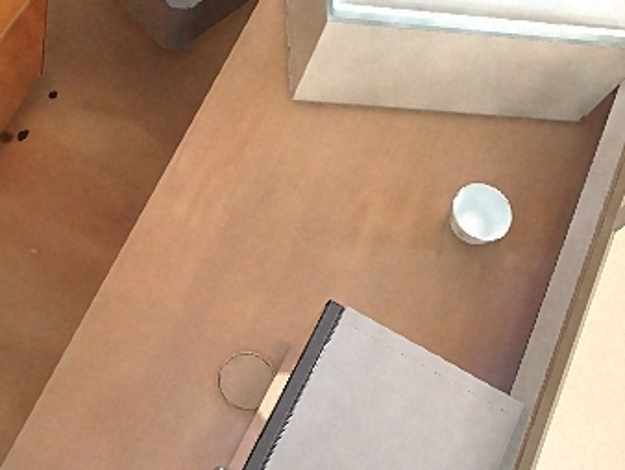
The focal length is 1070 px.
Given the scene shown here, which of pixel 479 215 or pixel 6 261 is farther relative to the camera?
pixel 6 261

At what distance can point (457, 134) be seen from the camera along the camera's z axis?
2018mm

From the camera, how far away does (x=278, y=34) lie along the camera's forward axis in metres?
2.004

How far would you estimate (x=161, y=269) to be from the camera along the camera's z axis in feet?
5.828

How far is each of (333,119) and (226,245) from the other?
0.328 metres

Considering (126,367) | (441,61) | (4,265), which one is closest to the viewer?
(126,367)

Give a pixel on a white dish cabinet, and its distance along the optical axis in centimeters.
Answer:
[413,19], 174.8 centimeters

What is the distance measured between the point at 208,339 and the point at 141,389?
0.139 m

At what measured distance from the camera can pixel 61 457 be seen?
1.622 metres

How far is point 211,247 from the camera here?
5.949 ft

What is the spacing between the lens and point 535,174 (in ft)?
6.645

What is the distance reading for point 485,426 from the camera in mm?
1525

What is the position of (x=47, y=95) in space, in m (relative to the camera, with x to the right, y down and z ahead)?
(-0.682, -0.358, 2.736)

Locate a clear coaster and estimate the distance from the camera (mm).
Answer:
[233, 382], 1731 mm

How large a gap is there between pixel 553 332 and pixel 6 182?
1.528 m

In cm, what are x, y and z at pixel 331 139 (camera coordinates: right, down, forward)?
(3.5, -17.2, 194.8)

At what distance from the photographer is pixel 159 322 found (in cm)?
174.1

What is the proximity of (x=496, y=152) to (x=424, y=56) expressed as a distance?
283 mm

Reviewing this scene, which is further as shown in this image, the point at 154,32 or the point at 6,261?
the point at 154,32
